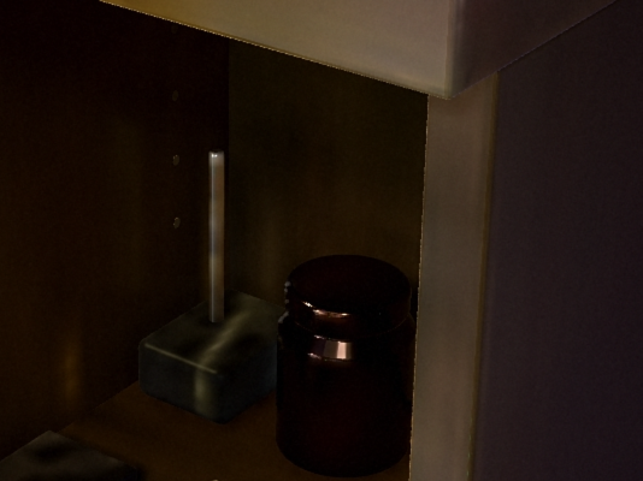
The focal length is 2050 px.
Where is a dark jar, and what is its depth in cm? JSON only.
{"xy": [335, 358], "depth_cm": 85.9}
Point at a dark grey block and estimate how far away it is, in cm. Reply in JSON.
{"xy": [181, 373], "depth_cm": 92.3}
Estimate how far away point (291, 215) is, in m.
0.956
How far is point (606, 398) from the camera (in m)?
0.495
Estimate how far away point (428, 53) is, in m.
0.384
